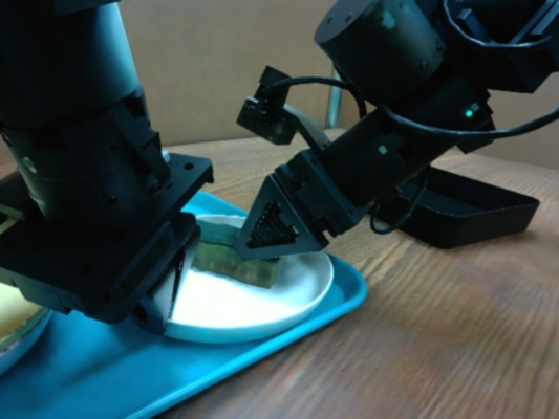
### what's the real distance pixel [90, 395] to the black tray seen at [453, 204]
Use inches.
About 20.9 inches apart.

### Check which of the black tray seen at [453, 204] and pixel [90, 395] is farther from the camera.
the black tray seen at [453, 204]

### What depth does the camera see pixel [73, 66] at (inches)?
Pixel [73, 66] sits about 5.2 inches away.

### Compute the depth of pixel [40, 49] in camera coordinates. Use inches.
Maybe 4.9 inches.

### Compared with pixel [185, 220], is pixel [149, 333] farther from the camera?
yep

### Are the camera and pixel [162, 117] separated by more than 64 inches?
nope

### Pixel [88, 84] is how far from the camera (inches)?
It's 5.4 inches away.

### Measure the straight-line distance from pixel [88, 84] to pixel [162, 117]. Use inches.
27.3 inches or so.

